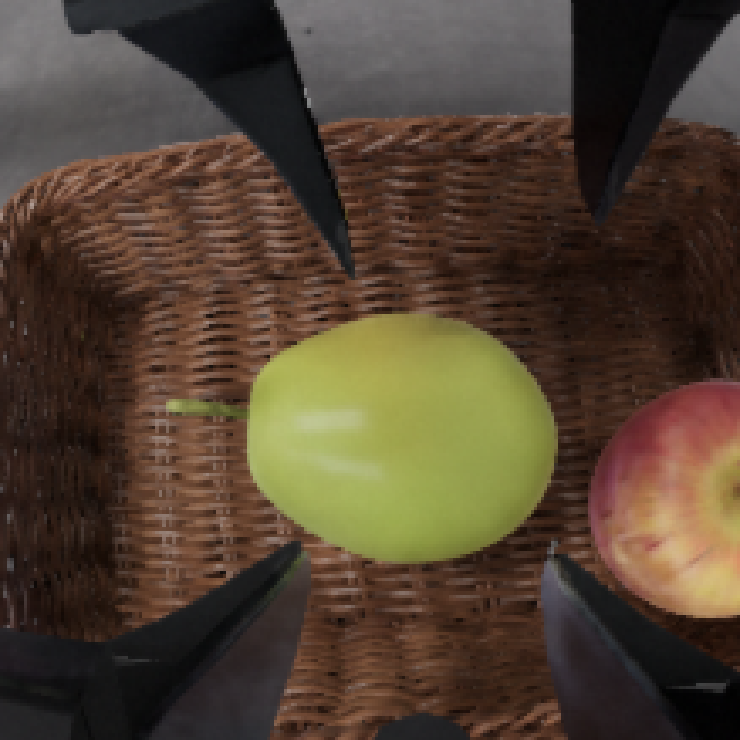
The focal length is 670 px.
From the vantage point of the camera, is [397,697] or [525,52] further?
[525,52]

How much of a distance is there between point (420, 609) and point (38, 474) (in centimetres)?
13.5

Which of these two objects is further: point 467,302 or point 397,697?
point 467,302

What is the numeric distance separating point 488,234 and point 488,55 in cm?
12.0

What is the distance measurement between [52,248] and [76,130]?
0.355ft

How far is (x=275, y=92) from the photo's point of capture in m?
0.11

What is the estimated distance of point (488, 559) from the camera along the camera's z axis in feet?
0.71

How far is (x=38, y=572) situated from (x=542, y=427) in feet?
0.53

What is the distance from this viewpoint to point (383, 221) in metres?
0.23

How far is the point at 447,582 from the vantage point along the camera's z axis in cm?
21.6

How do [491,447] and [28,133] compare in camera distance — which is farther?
[28,133]

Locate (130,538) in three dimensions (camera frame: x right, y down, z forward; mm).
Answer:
(-86, 57, 221)

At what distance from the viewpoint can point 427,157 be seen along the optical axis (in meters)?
0.21

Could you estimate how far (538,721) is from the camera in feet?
0.52

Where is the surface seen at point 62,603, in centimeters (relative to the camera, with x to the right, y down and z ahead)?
(-10.3, 7.2, 19.4)

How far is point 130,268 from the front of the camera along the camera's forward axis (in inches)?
9.32

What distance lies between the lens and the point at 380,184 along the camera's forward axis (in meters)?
0.22
